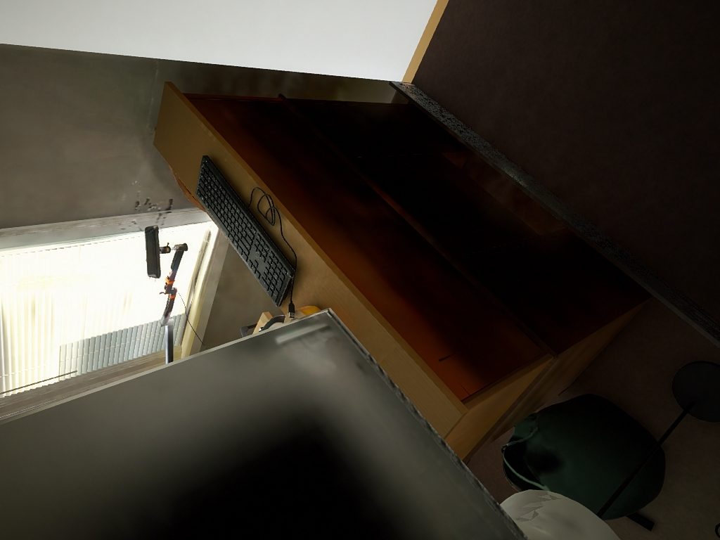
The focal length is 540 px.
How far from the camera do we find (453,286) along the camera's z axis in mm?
1396

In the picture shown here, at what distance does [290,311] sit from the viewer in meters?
1.22

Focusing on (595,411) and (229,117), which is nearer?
(229,117)

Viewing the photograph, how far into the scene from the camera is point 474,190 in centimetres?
191.9

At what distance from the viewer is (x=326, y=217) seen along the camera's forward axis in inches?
55.68

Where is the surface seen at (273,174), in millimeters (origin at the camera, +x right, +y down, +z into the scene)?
(-235, -261, 1479)

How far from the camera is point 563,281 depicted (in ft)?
5.41

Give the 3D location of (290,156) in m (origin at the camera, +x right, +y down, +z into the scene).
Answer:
(-0.203, -0.333, 1.593)

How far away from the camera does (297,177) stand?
1.51m

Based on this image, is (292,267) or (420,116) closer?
(292,267)

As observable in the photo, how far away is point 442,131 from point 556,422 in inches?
47.93

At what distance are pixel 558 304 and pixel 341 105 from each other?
108.1 cm

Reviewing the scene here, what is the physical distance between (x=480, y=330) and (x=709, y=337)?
0.80 metres

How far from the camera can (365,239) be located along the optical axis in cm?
140.6

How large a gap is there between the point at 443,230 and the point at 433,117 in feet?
2.39

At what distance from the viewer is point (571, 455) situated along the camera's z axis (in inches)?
68.62

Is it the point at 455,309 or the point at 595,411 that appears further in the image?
the point at 595,411

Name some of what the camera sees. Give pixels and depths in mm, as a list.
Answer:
- black keyboard (280,280): 1299 mm
- black usb cable (292,308): 1228 mm
